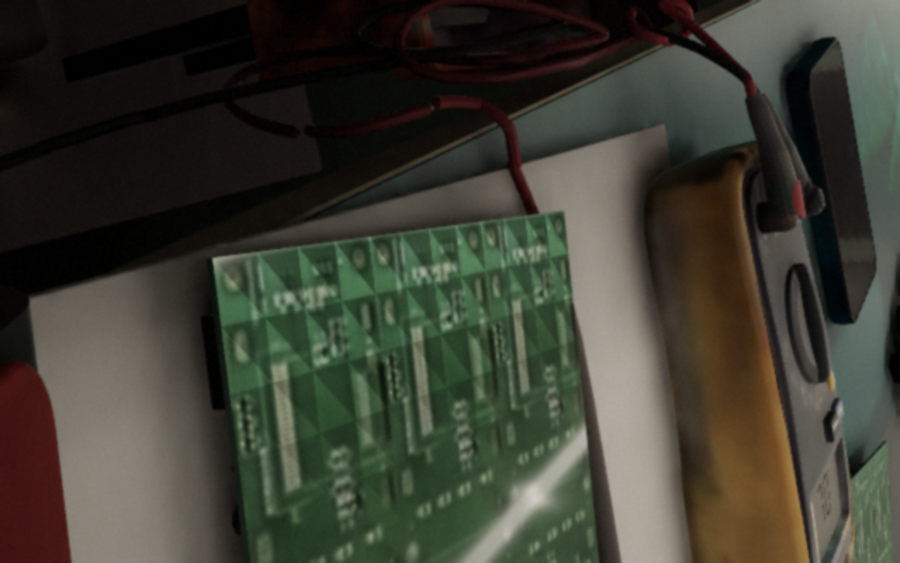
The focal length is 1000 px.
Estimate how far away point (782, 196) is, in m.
0.33
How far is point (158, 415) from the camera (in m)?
0.18
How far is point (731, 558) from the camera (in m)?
0.36
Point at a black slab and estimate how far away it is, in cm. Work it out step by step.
Location: (819, 155)
Edge pixels: (809, 46), (856, 322)
Apparent size = √((856 − 809)² + (322 − 46)²) = 280 px
True size ≈ 15.3 cm
Distance = focal length × true size / apparent size = 1000 × 15.3 / 280 = 54.6 cm
